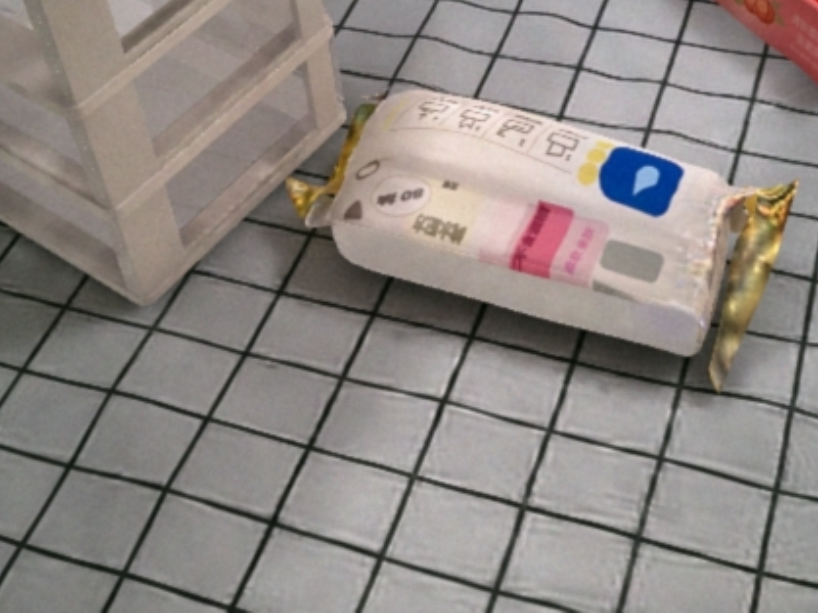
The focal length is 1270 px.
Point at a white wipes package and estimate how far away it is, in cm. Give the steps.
Pixel: (503, 192)
Opposite edges: (346, 141), (765, 289)
Apparent size = √((765 - 346)² + (289 - 141)²) = 444 px
True size ≈ 20.5 cm
Depth = focal length · true size / apparent size = 1270 · 20.5 / 444 = 58.6 cm
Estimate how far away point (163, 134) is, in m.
0.584
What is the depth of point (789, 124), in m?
0.665
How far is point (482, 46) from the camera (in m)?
0.721
